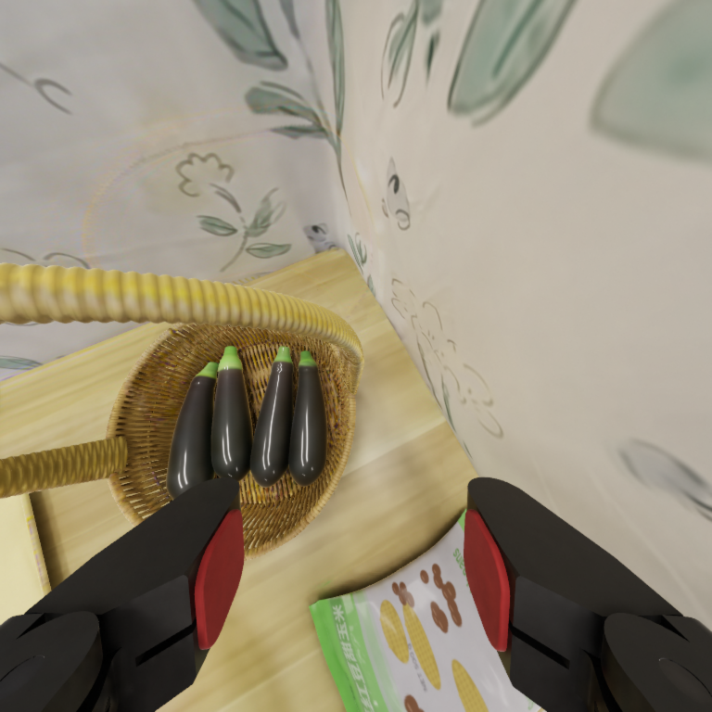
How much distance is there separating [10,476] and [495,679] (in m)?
0.426

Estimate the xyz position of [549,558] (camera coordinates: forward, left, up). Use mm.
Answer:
(68, -61, -64)

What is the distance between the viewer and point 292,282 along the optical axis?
0.361 metres

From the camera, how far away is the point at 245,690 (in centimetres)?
22.7

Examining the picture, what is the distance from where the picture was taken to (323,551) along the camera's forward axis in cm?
26.0

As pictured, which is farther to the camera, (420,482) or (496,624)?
(420,482)

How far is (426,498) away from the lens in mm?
275

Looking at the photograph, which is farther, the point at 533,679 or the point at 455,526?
the point at 455,526

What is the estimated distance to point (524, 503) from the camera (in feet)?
0.297

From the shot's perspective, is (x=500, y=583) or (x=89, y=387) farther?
(x=89, y=387)

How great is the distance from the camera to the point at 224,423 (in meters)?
0.248

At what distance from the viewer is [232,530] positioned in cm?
8.8

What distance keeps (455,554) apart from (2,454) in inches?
23.14

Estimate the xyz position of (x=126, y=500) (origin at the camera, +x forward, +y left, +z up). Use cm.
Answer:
(20.3, 21.4, -13.4)

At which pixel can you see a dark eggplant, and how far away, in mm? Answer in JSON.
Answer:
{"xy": [272, 458], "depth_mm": 235}

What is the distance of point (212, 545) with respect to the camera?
0.075 m

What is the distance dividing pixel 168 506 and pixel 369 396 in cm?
24.0

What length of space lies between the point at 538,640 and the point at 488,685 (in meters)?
0.266
